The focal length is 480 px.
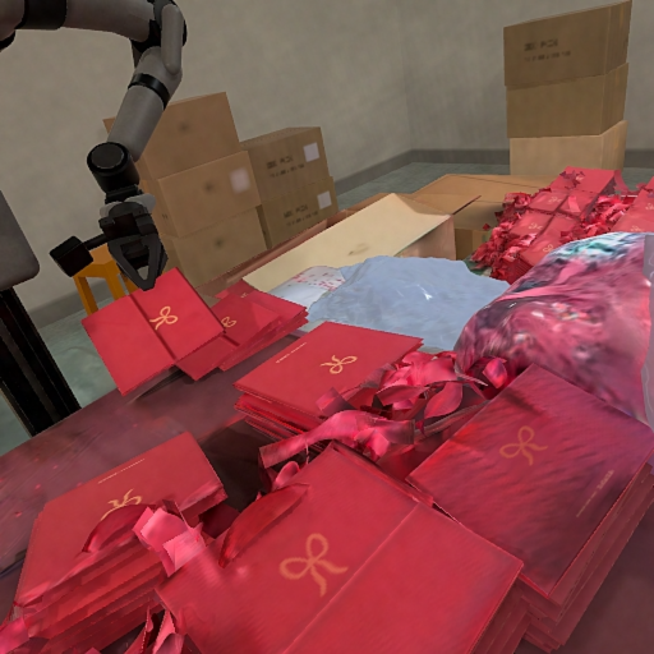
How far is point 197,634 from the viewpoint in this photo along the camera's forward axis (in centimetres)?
24.5

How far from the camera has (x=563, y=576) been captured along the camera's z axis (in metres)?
0.269

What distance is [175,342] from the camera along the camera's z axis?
58.7 centimetres

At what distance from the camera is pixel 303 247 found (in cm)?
110.9

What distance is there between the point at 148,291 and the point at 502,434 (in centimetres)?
48.8

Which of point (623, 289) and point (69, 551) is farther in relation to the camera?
point (623, 289)

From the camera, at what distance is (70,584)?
32.4 cm

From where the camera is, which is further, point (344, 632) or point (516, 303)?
point (516, 303)

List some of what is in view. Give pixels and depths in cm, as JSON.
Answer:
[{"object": "red paper gift bag", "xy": [156, 342], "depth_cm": 58.7}]

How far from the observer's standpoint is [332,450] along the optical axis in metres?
0.330

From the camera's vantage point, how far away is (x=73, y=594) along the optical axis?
0.331 m

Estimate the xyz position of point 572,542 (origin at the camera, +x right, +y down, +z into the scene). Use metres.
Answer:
(0.141, 0.124, 0.278)

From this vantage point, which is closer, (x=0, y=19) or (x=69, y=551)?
(x=69, y=551)

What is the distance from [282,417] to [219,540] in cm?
18.6

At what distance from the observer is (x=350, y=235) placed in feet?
3.797

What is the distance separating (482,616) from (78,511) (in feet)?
1.070

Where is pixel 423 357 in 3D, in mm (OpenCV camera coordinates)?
(81, 25, 408)

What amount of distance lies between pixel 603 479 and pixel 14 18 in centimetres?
82.6
